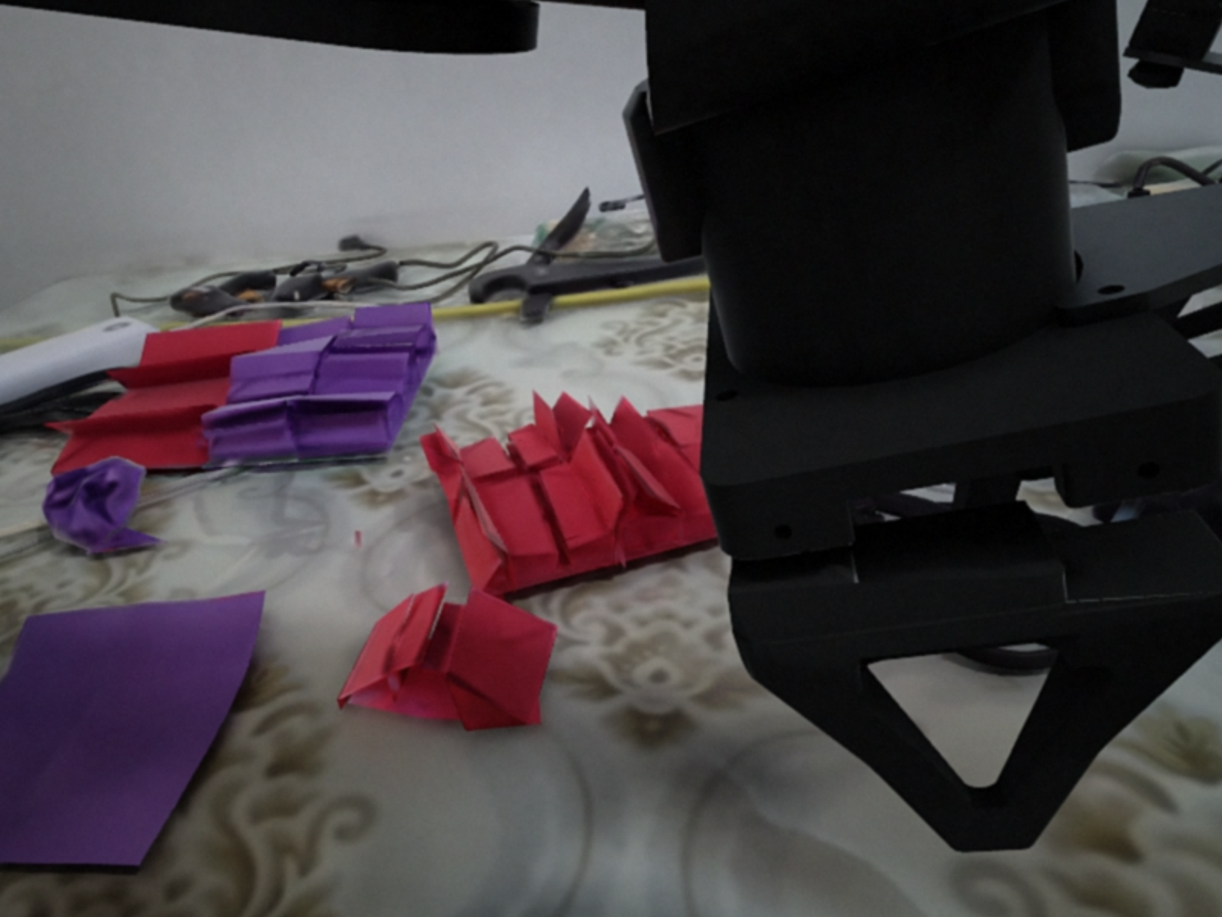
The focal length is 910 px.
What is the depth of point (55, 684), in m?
0.377
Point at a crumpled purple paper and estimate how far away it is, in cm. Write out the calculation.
Position in the image: (98, 514)
Opposite edges: (86, 466), (111, 550)
Span in pixels = sqrt((111 - 86)**2 + (550 - 466)**2) = 88 px
Actual span ~ 4.8 cm
Distance = focal length * actual span / span in pixels = 910 * 4.8 / 88 = 49.6 cm
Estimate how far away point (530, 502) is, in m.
0.399
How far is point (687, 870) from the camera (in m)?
0.259
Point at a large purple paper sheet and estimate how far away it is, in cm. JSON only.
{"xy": [106, 681], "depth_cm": 37.4}
